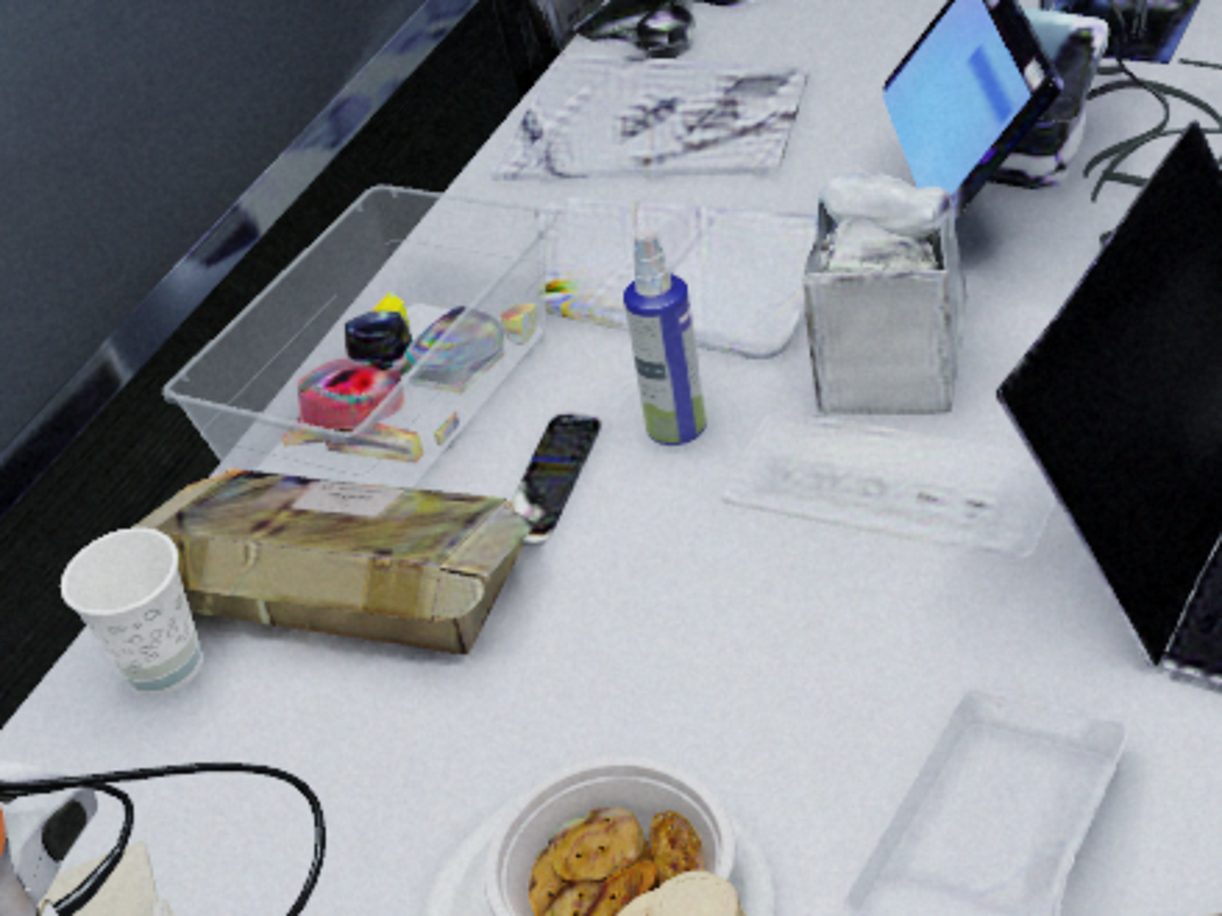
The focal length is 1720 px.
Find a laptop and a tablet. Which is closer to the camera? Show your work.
Laptop: at (1162, 380), depth ≈ 118.5 cm
Tablet: at (1022, 129), depth ≈ 137.5 cm
Compare the depths: 118.5 < 137.5
Answer: laptop
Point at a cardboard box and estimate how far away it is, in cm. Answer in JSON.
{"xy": [374, 538], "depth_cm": 127.7}
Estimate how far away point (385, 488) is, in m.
1.360
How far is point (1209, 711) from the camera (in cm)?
112.0
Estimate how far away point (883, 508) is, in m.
1.313
